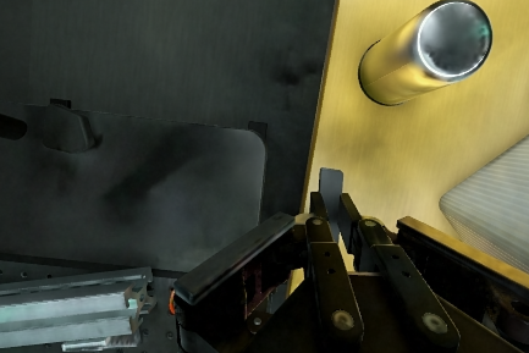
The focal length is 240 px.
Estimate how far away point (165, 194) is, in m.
0.25
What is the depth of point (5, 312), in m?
0.21
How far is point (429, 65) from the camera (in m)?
0.15
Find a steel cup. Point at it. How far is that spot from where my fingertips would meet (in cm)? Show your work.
Where the fingertips would meet: pixel (329, 206), depth: about 16.9 cm
Steel cup: pixel (420, 42), depth: about 14.6 cm
Forward = object depth - fingertip depth = 14.6 - 16.9 = -2.3 cm
Right of the fingertips: about 5.2 cm
Down from the fingertips: about -10.4 cm
Distance = sqrt(forward^2 + right^2 + down^2) = sqrt((-2.3)^2 + 5.2^2 + (-10.4)^2) = 11.9 cm
